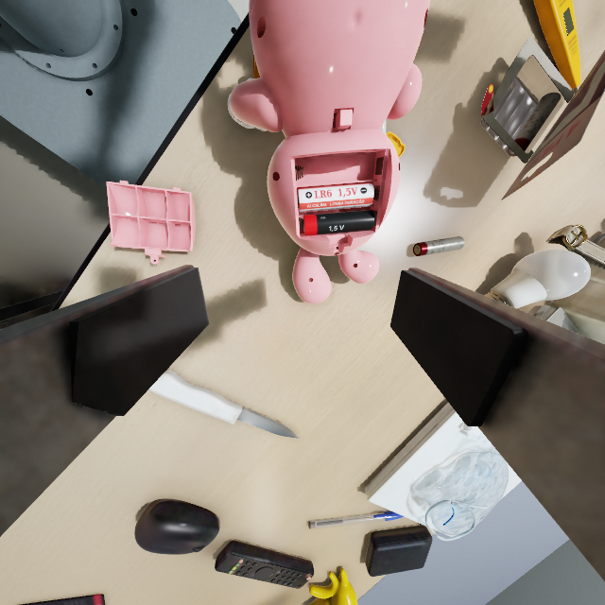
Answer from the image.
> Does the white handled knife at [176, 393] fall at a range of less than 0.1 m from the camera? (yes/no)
no
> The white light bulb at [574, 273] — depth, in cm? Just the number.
19.2
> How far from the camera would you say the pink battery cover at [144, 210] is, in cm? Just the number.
16.5
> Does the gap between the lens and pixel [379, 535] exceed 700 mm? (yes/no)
no
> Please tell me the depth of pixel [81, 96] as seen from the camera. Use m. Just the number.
0.441
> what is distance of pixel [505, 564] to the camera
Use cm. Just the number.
103.5
